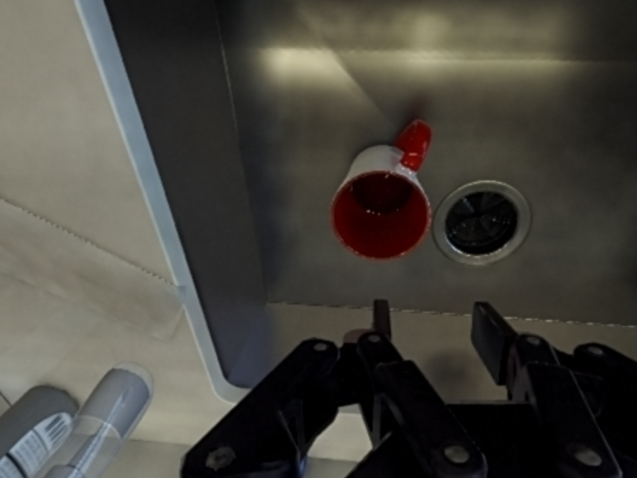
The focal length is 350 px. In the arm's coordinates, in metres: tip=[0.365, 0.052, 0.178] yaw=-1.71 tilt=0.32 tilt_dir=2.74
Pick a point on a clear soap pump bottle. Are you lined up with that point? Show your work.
Clear soap pump bottle: at (71, 464)
Where the gripper would land: (418, 189)
Error right in the image ≈ -0.260 m
Error up in the image ≈ -0.178 m
Image right, in the arm's axes = (cos(yaw), sin(yaw)) = (cos(-1.71), sin(-1.71)) = (-0.139, -0.990)
Image up, in the arm's axes = (-sin(yaw), cos(yaw)) = (0.990, -0.139)
Move = error right * image right + error up * image up = -0.260 * (-0.139, -0.990) + (-0.178) * (0.990, -0.139) = (-0.140, 0.282) m
Target = tip + move = (0.365, 0.052) + (-0.140, 0.282) = (0.225, 0.334) m
Distance to move = sqrt((-0.140)^2 + 0.282^2) = 0.315 m
Lined up (within 0.02 m)? 0.315 >= 0.02, so no
